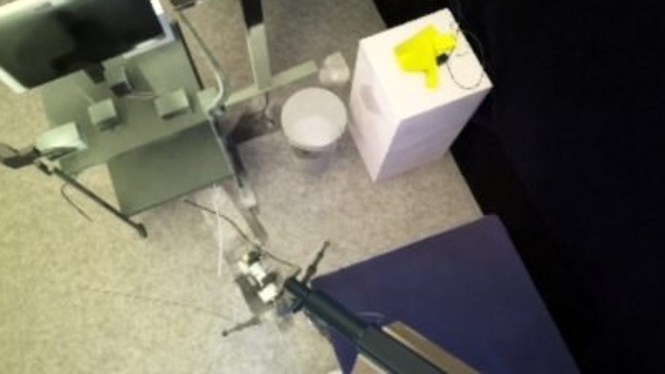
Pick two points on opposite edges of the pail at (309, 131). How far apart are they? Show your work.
Physical size: about 25.4 cm
Edges: (287, 139), (345, 119)
Apparent size = sqrt((345 - 287)^2 + (139 - 119)^2) = 61 px
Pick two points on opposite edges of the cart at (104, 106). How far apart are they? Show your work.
Physical size: about 61.1 cm
Edges: (47, 148), (199, 38)
Apparent size = sqrt((199 - 47)^2 + (148 - 38)^2) = 188 px
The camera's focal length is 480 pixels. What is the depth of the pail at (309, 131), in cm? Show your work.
Distance from the camera = focal length * physical size / apparent size = 480 * 25.4 / 61 = 199.9 cm
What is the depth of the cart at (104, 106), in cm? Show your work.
Distance from the camera = focal length * physical size / apparent size = 480 * 61.1 / 188 = 156.0 cm
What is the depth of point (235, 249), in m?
2.335
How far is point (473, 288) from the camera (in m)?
1.363
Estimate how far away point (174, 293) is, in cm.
229.4
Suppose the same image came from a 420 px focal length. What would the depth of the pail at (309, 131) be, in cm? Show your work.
Distance from the camera = focal length * physical size / apparent size = 420 * 25.4 / 61 = 174.9 cm
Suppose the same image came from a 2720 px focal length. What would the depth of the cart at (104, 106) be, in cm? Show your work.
Distance from the camera = focal length * physical size / apparent size = 2720 * 61.1 / 188 = 884.0 cm
